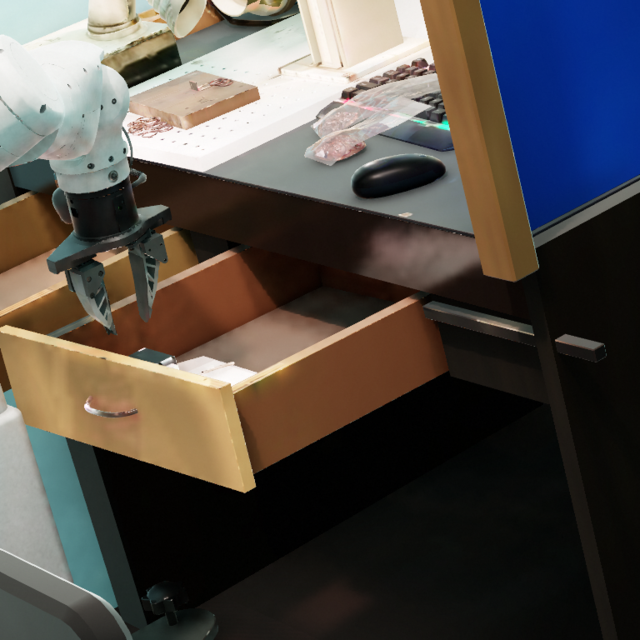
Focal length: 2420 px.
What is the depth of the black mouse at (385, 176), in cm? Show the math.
Physical size ≈ 10.0 cm
Edge pixels: (350, 185), (442, 162)
Size in pixels = √((442 - 350)² + (185 - 162)²) = 95 px
Distance = focal length · physical size / size in pixels = 2420 · 10.0 / 95 = 254.7 cm
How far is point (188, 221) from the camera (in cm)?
285.0
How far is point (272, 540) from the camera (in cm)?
354.5
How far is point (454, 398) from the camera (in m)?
3.711
